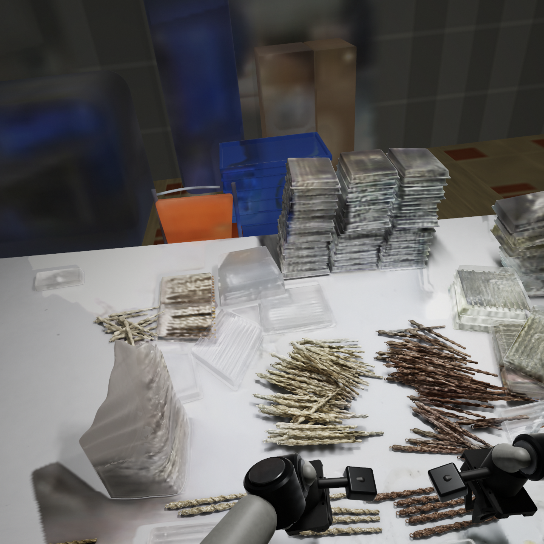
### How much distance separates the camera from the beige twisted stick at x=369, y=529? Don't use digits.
seventy-four centimetres

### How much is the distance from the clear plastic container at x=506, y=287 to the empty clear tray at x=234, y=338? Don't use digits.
seventy-one centimetres

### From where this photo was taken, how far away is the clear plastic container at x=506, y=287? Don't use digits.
one hundred eleven centimetres

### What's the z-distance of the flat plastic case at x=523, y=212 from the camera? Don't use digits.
one hundred ten centimetres

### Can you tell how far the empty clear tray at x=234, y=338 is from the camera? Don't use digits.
one hundred fourteen centimetres

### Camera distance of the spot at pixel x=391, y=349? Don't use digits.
one hundred three centimetres

